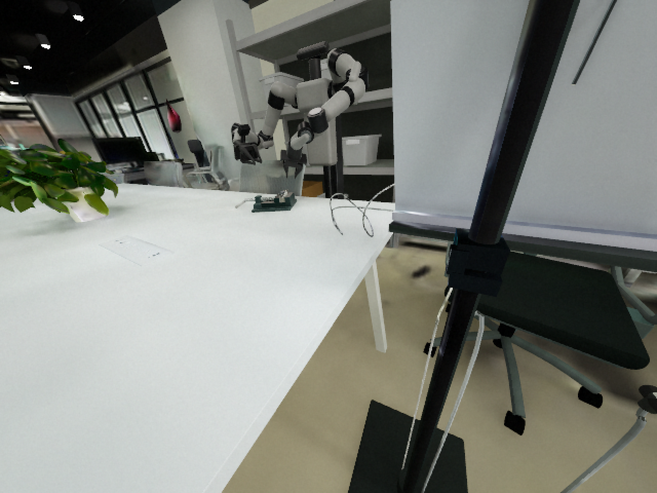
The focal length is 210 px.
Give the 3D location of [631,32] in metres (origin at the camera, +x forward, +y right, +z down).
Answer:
(0.156, 0.227, -0.160)

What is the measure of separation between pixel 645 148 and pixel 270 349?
422mm

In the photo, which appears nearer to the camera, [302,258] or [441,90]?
[441,90]

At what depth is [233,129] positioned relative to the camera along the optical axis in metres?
0.97

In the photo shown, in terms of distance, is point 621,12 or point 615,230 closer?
point 621,12

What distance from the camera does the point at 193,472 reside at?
168mm

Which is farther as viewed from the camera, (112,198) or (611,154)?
(112,198)

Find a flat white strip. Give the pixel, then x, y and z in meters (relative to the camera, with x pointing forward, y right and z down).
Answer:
[130,251], at (0.551, -0.523, 0.012)

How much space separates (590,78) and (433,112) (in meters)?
0.12

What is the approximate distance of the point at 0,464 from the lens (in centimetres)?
18.1

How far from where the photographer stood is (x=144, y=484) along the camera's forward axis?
16.4 centimetres

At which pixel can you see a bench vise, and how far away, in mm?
(263, 205), 800 mm

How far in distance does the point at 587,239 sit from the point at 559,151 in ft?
0.34

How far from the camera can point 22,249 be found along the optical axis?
0.63 m

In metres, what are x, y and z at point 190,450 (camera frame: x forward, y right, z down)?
(0.180, -0.119, 0.176)

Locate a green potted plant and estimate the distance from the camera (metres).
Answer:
(80, 200), 0.812 metres

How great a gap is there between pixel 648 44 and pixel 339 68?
981mm

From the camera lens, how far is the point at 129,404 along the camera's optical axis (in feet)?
0.71

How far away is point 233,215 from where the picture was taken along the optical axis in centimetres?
77.7

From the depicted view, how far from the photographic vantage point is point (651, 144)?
0.18 meters
